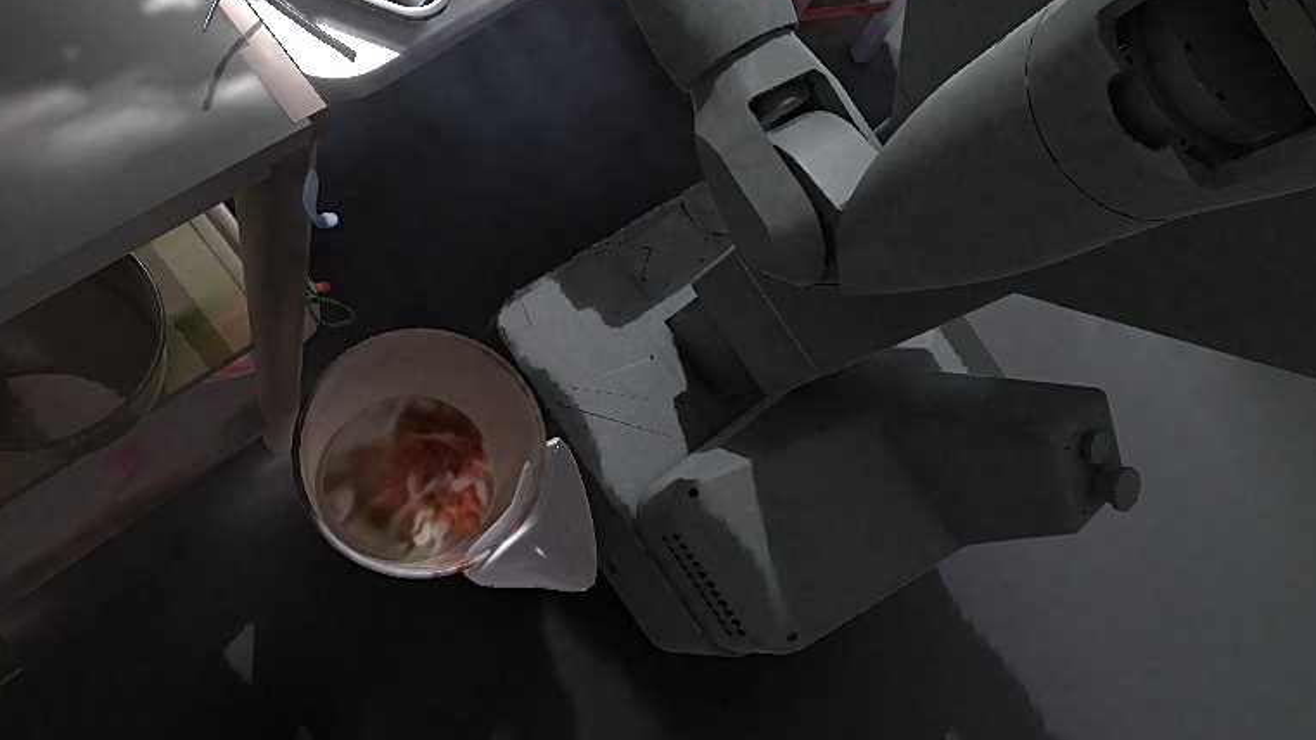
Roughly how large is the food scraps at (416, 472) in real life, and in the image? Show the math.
Real size ≈ 19.4 cm
Opposite edges: (351, 538), (470, 419)
Size in the image = sqrt((470 - 351)^2 + (538 - 419)^2) = 168 px
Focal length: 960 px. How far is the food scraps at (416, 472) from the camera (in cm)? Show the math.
Depth = focal length * real size / size in the image = 960 * 19.4 / 168 = 110.9 cm
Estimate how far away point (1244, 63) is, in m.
0.364
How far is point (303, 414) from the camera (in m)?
0.968
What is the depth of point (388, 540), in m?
1.104
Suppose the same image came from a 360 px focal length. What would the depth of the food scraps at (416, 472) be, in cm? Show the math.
Depth = focal length * real size / size in the image = 360 * 19.4 / 168 = 41.6 cm
